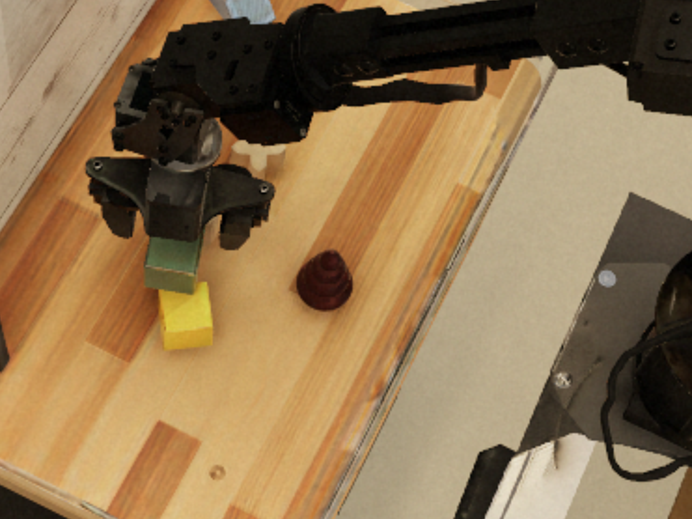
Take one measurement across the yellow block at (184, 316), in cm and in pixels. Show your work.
Real size ≈ 3.3 cm
Endpoints: (182, 293), (188, 347)
Apparent size = √((188 - 182)² + (347 - 293)²) = 54 px
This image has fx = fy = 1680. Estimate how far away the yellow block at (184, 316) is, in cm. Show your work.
Depth = focal length · real size / apparent size = 1680 · 3.3 / 54 = 102.7 cm
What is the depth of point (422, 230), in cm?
103.9
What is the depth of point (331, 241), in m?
1.026
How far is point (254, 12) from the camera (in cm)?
108.2
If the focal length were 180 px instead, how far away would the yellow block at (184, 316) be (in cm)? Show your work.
Depth = focal length · real size / apparent size = 180 · 3.3 / 54 = 11.0 cm
